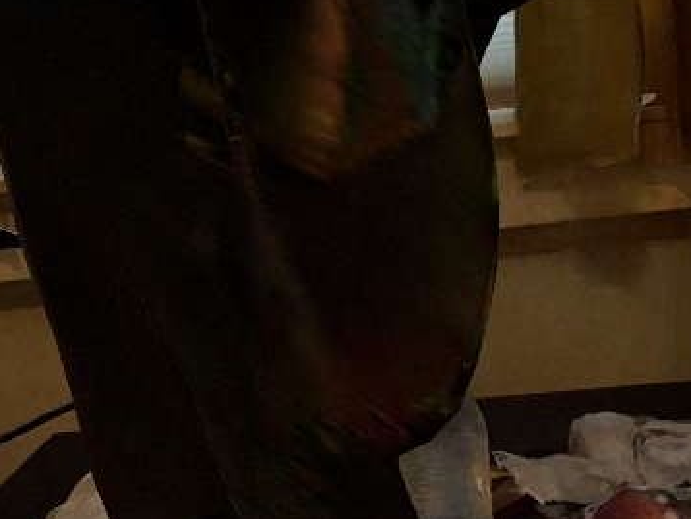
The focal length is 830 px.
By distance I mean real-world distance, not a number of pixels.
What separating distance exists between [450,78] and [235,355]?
0.097m

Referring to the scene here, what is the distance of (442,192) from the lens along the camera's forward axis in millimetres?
234

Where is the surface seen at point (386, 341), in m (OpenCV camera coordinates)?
(0.011, 0.023, 0.224)

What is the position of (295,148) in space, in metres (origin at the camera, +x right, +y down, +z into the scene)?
(-0.014, -0.031, 0.236)

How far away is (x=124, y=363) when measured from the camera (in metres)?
0.222

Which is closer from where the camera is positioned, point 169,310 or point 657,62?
point 169,310

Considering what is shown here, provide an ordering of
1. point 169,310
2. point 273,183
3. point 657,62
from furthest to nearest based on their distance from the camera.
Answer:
point 657,62 > point 273,183 > point 169,310

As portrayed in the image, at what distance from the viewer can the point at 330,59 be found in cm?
23.5

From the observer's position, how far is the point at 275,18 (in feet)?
0.771

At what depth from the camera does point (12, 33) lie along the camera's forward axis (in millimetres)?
232

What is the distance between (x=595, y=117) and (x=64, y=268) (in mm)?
1019

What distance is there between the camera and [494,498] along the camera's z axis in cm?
72.0

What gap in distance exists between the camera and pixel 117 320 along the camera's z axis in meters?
0.220

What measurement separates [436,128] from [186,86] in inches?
2.77

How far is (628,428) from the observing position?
74.5 centimetres

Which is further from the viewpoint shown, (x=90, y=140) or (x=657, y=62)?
(x=657, y=62)

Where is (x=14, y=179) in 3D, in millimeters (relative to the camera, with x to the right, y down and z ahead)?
(-90, -22, 227)

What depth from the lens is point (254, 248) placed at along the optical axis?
0.751 ft

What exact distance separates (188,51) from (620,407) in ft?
2.811

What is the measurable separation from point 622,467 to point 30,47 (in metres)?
0.628

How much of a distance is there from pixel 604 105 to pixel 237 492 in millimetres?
1027

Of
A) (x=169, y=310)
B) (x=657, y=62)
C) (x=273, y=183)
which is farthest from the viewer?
(x=657, y=62)
